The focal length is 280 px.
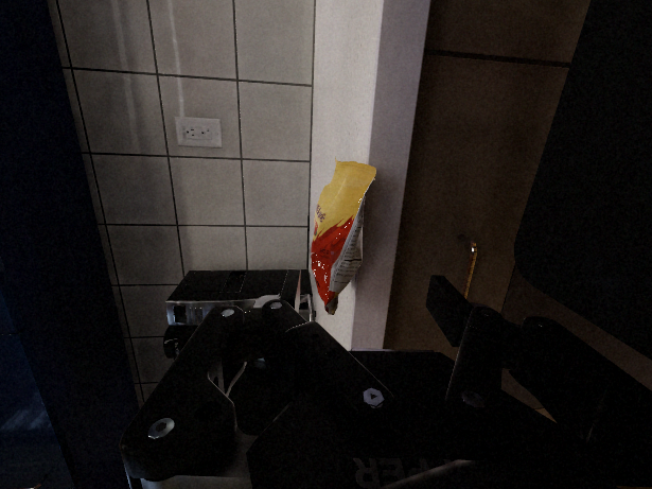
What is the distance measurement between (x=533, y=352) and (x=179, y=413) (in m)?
0.125

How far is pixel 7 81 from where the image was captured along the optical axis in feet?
1.803

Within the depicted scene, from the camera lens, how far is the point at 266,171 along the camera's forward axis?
825 mm

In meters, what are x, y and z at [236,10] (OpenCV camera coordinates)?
(-0.223, -0.584, 0.688)

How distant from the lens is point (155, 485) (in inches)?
2.40

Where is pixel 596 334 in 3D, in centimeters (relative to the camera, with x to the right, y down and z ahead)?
(36.9, 12.3, 38.3)

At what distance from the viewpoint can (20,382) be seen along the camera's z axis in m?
0.547

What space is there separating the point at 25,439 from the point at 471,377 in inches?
37.09

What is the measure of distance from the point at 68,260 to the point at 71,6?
606 millimetres

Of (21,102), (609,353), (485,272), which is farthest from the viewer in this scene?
(21,102)

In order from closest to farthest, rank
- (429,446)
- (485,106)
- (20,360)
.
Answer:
1. (429,446)
2. (485,106)
3. (20,360)

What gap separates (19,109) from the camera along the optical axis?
0.574 metres

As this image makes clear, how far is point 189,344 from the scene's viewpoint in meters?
0.089

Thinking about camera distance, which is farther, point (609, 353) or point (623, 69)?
point (609, 353)

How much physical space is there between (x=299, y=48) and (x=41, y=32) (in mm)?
588

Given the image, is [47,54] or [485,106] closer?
[485,106]

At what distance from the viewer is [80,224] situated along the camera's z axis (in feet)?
2.442

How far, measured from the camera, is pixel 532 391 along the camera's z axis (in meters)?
0.110

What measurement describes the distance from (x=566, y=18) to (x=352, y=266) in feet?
0.953

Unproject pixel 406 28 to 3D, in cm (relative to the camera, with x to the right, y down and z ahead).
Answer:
(6.0, -16.2, 20.8)

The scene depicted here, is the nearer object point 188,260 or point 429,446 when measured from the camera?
point 429,446

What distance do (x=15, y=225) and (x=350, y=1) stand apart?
754 millimetres

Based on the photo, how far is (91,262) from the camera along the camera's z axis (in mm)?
790
